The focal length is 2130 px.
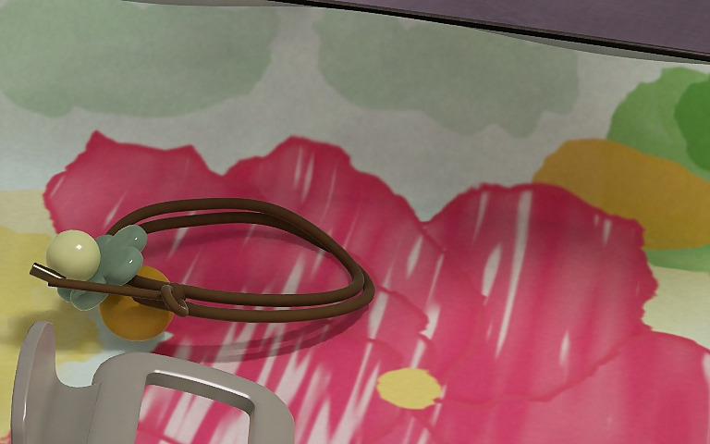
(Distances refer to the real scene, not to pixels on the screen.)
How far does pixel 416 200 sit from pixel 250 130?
0.044 metres

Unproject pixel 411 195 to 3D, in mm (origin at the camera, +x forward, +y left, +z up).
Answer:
(508, -14, 6)

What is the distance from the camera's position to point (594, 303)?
18.70 inches

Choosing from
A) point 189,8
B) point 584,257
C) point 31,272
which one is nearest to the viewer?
point 31,272

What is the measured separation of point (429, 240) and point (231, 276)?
49mm

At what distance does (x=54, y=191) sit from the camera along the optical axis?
0.509 meters

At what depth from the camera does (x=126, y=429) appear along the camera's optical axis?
36.5 cm

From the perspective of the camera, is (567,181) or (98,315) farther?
(567,181)

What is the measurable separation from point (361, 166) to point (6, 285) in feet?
0.302

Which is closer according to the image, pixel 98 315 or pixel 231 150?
pixel 98 315

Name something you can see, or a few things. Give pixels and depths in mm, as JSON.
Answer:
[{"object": "brown hair tie", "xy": [102, 271], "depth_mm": 444}]

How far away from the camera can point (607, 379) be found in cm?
44.9

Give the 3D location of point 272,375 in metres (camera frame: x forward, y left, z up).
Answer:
(0.446, 0.017, -0.032)

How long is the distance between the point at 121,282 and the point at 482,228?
99 millimetres

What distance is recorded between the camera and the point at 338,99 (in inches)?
20.22

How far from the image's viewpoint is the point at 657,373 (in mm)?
452

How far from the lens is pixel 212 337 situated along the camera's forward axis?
0.457 meters

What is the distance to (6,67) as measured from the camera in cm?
52.7
